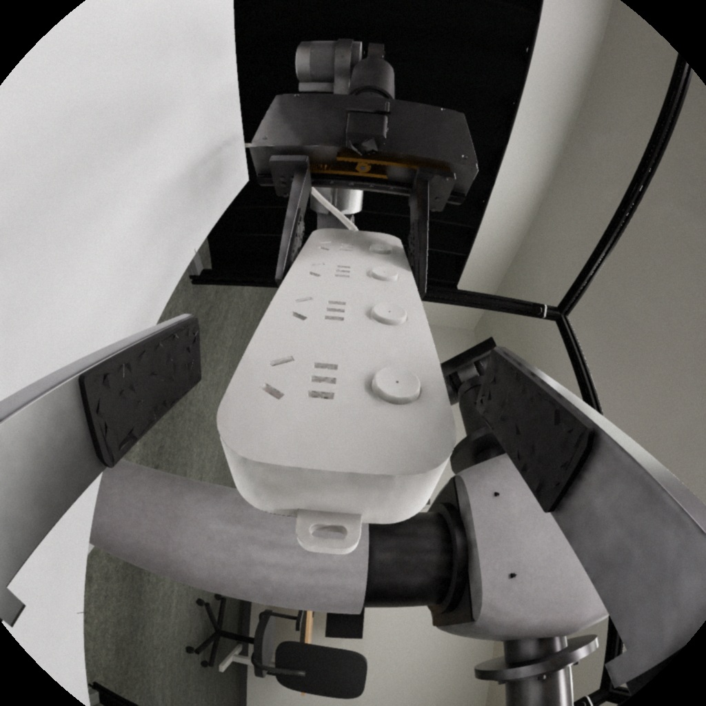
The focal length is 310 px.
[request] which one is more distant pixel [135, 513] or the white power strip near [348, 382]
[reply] pixel [135, 513]
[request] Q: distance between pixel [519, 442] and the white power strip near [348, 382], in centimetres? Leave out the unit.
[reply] 5.2
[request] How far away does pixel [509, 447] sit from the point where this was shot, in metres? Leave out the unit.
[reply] 0.072
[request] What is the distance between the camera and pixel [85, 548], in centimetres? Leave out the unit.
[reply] 13.9
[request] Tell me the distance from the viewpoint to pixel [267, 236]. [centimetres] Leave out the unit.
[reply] 145.2
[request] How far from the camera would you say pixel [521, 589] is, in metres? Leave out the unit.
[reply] 0.230
